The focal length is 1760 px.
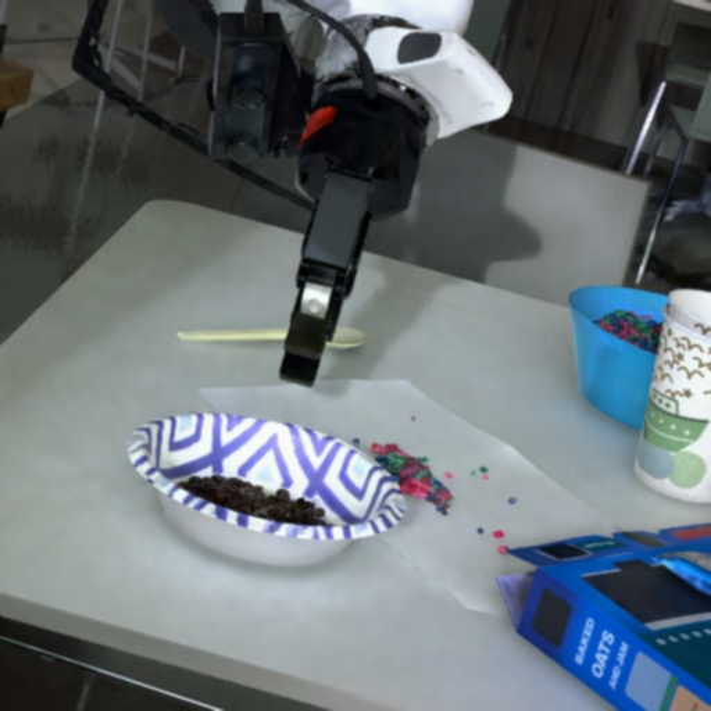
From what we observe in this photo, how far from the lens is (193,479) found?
975 millimetres

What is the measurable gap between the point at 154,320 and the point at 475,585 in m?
0.38

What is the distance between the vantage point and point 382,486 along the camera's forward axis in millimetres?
969

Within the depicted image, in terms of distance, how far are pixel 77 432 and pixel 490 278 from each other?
82.2 centimetres

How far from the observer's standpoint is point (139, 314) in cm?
123.8

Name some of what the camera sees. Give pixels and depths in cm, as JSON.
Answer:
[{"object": "silver blue wrapper", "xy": [697, 572], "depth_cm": 92.1}, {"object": "cream spoon", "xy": [224, 336], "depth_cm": 122.5}, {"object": "patterned paper bowl", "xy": [295, 464], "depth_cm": 100.7}]

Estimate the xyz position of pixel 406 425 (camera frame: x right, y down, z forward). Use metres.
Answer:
(0.033, 0.046, 1.159)

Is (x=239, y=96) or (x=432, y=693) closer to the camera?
(x=432, y=693)

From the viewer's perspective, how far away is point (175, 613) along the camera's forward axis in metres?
0.85

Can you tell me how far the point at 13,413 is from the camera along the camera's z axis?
1.02 metres

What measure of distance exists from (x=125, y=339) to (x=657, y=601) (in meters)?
0.44

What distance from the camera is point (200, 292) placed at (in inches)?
51.94

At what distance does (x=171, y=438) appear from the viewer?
97.4cm

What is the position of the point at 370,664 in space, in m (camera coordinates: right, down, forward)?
(0.007, 0.149, 0.848)

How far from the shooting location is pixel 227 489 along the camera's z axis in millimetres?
977

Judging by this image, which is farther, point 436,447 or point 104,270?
point 104,270

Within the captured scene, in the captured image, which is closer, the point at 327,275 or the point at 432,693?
the point at 432,693

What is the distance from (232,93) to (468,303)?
444 millimetres
